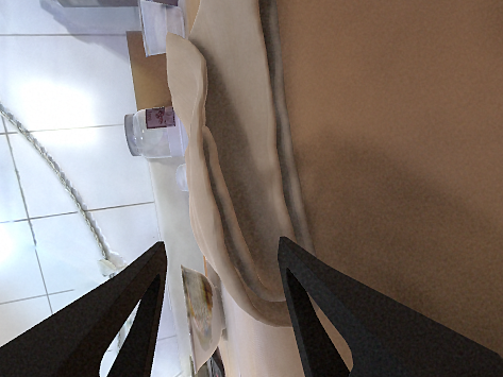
how far forward must the claw go to be level with the white bowl seen at (204, 313)
Answer in a sentence.
Answer: The remaining forward travel before the fingers are even with the white bowl seen at (204, 313) is 20.8 cm.
The white bowl seen at (204, 313) is on the left or the right of the end effector? Answer in a sentence.
Answer: To line up with the white bowl seen at (204, 313), the gripper must shift left.
closer to the fingers: the large folded sheet seen at (224, 64) or pixel (248, 89)
Answer in a sentence.
Answer: The fingertips lie closer to one of the large folded sheet seen at (224, 64) and pixel (248, 89): pixel (248, 89).
How far is pixel (314, 250) beyond where the jaws currently end, along the gripper axis? Answer in a sentence.
Answer: Along the gripper's pointing direction, pixel (314, 250) lies ahead of the fingertips by 1.2 cm.
How far should I advance the hand so its fingertips are level with pixel (323, 43)? Answer in a sentence.
Answer: Moving straight along its axis, the tool tip reaches the level of pixel (323, 43) after 3.5 cm.
in my own camera frame should I move up or down so I'm pointing straight at the white bowl seen at (204, 313)
Answer in a sentence.
Answer: Pointing the TCP at the white bowl seen at (204, 313) means moving it in the image down.
